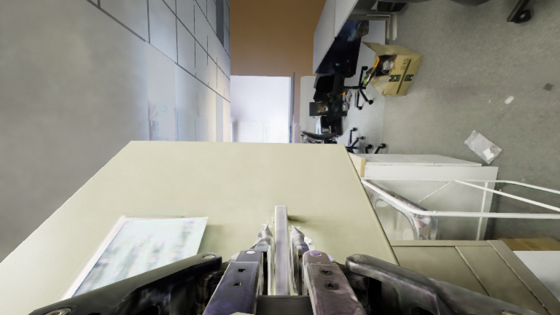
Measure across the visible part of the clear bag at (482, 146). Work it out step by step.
Physical size ~ 23.6 cm
Opposite edges: (469, 135), (495, 157)
Size in pixels = sqrt((495 - 469)**2 + (157 - 135)**2) = 34 px
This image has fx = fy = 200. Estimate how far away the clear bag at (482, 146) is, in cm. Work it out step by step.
Distance = focal length * physical size / size in pixels = 200 * 23.6 / 34 = 138.8 cm
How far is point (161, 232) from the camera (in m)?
0.170
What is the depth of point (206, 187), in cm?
22.0
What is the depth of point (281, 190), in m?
0.219
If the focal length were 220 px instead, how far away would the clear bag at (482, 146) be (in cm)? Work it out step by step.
Distance = focal length * physical size / size in pixels = 220 * 23.6 / 34 = 152.7 cm
